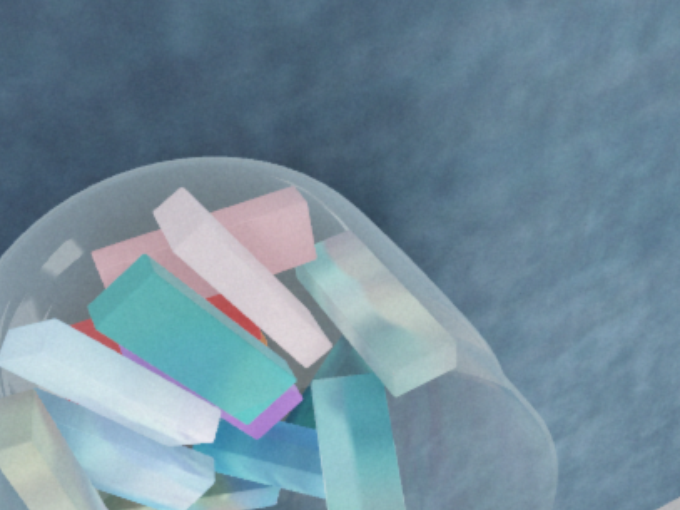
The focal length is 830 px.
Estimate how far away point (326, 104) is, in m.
0.165
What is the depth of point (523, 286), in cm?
22.6
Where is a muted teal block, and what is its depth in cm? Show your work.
Location: (353, 440)
Edges: (324, 490), (400, 479)
Apparent size = √((400 - 324)² + (490 - 479)²) = 77 px
Actual size ≈ 1.5 cm
Distance = focal length · actual size / apparent size = 830 · 1.5 / 77 = 16.2 cm
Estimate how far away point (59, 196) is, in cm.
15.1
